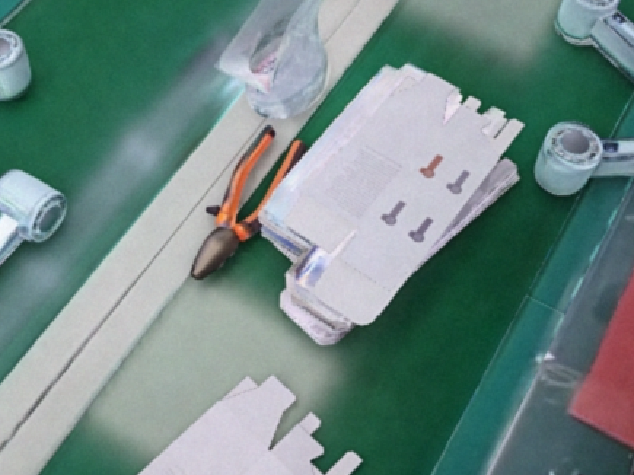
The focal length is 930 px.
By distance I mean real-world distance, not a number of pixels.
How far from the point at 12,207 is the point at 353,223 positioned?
1.112 feet

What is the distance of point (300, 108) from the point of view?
103.9cm

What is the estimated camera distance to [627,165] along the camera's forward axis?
100.9 cm

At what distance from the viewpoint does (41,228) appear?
3.026ft

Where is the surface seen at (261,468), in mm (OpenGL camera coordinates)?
(-50, -207, -843)

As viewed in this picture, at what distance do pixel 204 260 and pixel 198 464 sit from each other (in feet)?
0.662

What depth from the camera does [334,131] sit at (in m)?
0.955

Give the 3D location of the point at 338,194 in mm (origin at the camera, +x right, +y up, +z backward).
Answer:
(21, 42, -914)

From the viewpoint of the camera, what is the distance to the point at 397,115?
0.970 m

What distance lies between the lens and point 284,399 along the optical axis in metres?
0.879

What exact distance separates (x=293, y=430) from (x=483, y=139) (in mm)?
351

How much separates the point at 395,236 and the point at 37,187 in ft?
1.182

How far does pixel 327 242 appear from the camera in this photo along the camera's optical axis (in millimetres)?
886

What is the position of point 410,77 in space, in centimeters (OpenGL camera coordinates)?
(9.9, 17.1, -99.9)

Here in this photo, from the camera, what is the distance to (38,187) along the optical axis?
3.010 feet

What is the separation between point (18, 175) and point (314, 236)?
30.9cm

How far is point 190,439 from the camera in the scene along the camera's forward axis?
2.798ft
